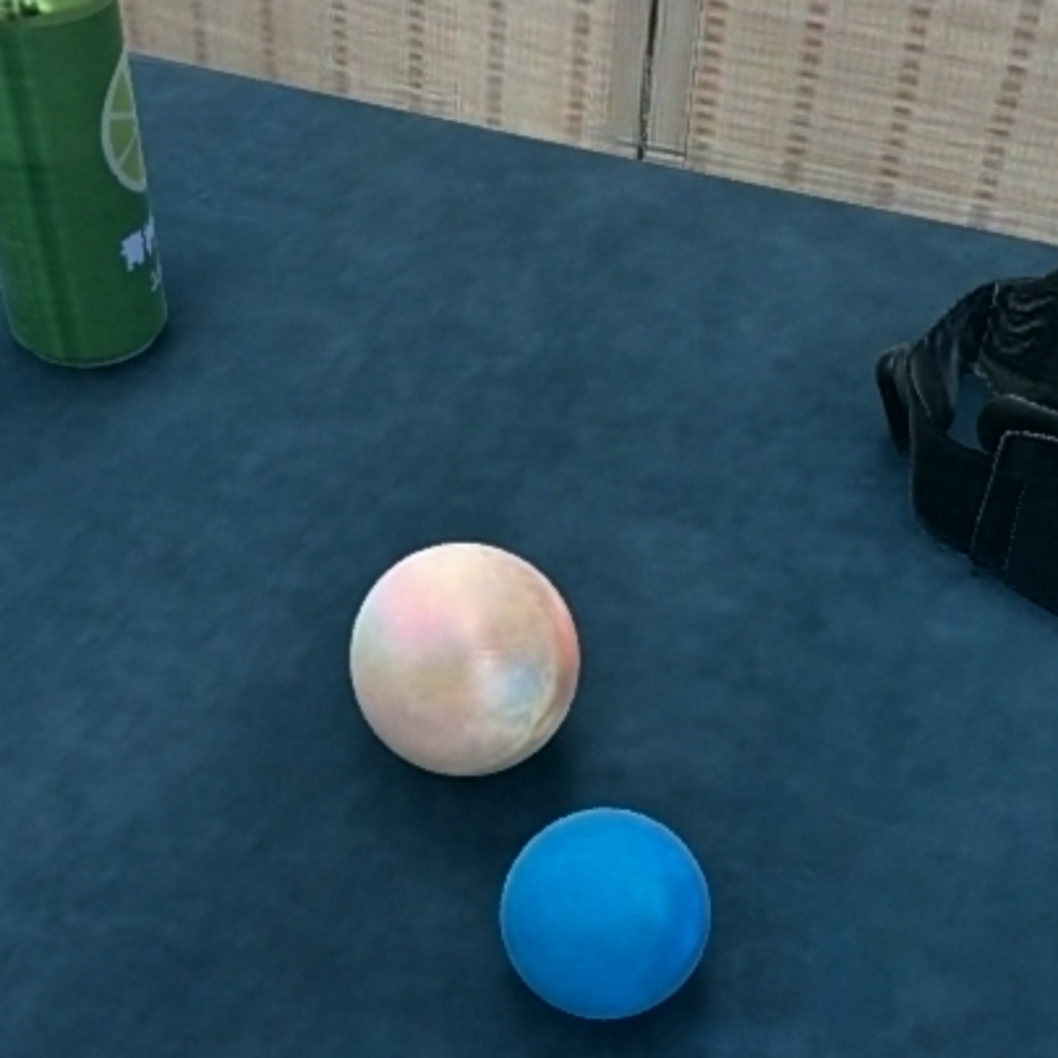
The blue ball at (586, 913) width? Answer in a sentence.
I'd say 5.0 centimeters.

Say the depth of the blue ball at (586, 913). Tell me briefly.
Approximately 33.8 centimeters.

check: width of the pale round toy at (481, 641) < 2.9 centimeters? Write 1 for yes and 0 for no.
0

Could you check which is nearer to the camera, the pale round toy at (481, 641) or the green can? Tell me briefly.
The pale round toy, it seems.

